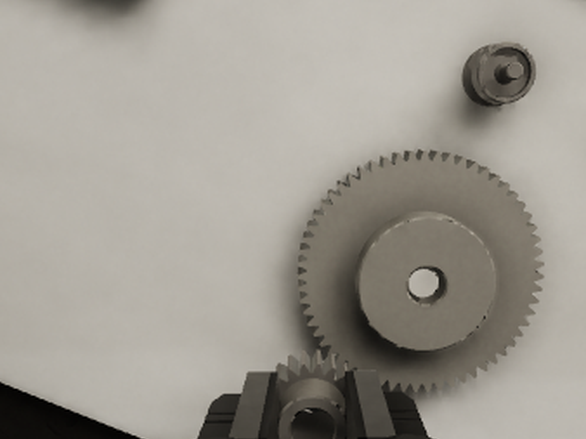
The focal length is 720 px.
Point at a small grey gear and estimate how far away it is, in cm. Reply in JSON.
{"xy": [325, 389], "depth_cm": 15.6}
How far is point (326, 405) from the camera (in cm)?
15.2
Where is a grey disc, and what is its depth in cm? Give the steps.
Position in the image: (351, 268)
Endpoints: (308, 220), (524, 315)
Size in pixels = √((524 - 308)² + (315 - 220)²) = 236 px
Physical size ≈ 6.1 cm
Depth = focal length · physical size / size in pixels = 720 · 6.1 / 236 = 18.6 cm
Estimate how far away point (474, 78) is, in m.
0.170
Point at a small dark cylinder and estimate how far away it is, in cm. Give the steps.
Position in the image: (498, 85)
Endpoints: (463, 83), (535, 65)
Size in pixels = √((535 - 463)² + (83 - 65)²) = 74 px
Physical size ≈ 1.8 cm
Depth = focal length · physical size / size in pixels = 720 · 1.8 / 74 = 17.5 cm
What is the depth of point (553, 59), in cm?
18.0
